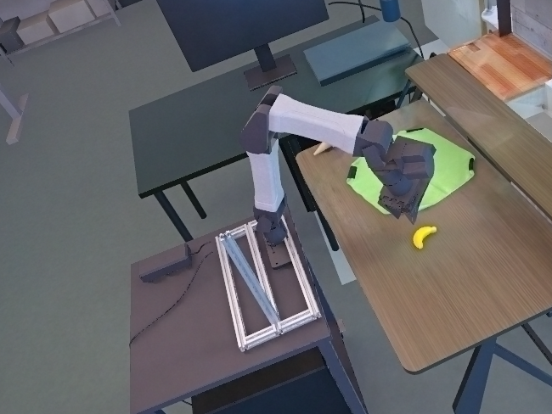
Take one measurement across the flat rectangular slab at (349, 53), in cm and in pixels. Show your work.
Actual size ≈ 36.3 cm
Opposite edges: (311, 69), (401, 33)
Size in pixels = sqrt((401 - 311)^2 + (69 - 33)^2) = 97 px
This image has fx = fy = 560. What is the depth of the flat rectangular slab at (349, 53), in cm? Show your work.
Distance = focal length * actual size / size in pixels = 560 * 36.3 / 97 = 209.6 cm
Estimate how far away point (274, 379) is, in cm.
140.6
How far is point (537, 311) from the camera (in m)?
1.079
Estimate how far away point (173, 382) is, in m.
1.239
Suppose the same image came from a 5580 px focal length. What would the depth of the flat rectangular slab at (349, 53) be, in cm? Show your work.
Distance = focal length * actual size / size in pixels = 5580 * 36.3 / 97 = 2088.2 cm
